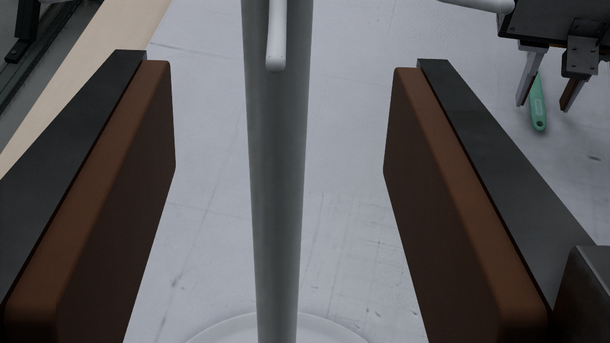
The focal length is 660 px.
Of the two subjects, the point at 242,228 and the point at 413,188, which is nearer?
the point at 413,188

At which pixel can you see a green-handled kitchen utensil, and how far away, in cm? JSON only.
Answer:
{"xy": [539, 108], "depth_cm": 68.1}

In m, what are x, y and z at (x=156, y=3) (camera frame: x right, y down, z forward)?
(-0.179, -0.202, 0.802)

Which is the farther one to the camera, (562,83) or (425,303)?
(562,83)

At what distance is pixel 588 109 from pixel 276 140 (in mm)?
586

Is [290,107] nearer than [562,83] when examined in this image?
Yes

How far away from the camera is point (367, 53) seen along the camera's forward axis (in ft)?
2.404

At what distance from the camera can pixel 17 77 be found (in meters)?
1.534

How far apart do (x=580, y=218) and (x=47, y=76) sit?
1.322 metres

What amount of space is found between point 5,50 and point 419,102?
1.746 m

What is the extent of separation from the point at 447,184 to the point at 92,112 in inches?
1.34

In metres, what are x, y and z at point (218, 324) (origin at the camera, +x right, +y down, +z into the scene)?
(-0.066, 0.117, 0.510)

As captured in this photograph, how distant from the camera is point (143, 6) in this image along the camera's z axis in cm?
79.7

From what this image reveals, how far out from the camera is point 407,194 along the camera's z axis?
0.071 m

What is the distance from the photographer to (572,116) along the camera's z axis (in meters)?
0.686

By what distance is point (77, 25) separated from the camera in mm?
1694

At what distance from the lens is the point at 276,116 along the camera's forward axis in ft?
0.617

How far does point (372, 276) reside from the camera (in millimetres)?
556
